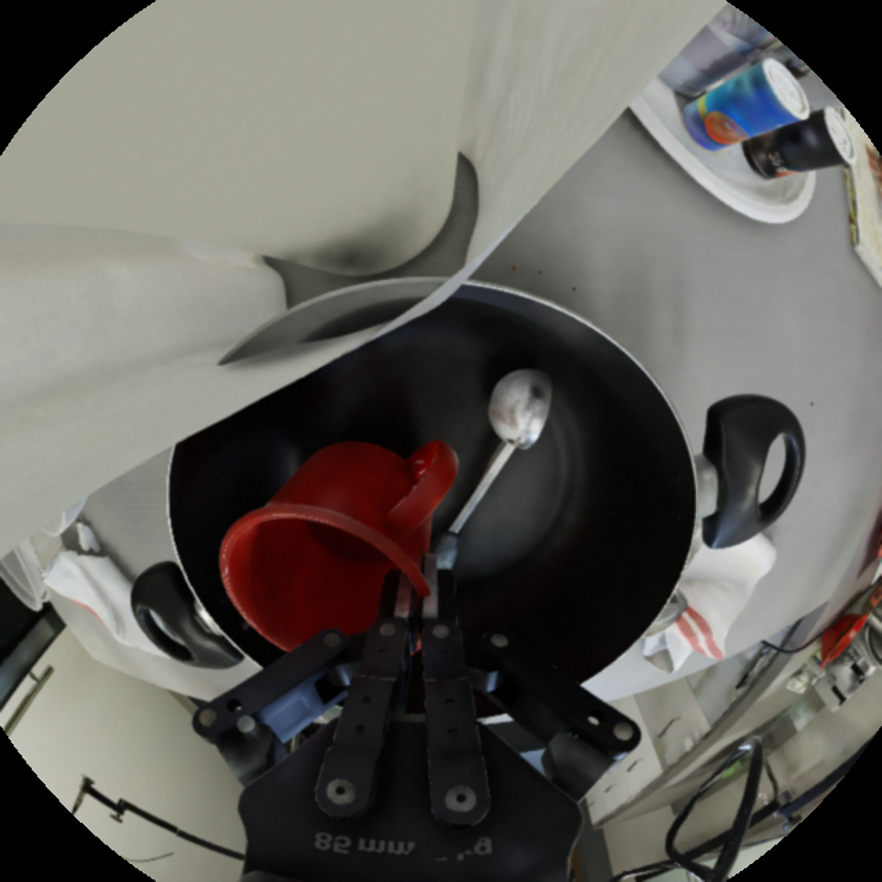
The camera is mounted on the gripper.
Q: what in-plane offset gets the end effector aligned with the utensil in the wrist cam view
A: 4.6 centimetres right; 5.0 centimetres up.
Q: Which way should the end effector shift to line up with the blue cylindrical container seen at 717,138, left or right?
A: Right.
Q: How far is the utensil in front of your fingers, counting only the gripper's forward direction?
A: About 4.7 centimetres.
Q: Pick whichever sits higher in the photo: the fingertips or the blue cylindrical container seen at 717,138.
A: The blue cylindrical container seen at 717,138.
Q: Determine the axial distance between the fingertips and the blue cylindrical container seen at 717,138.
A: About 6.8 centimetres.
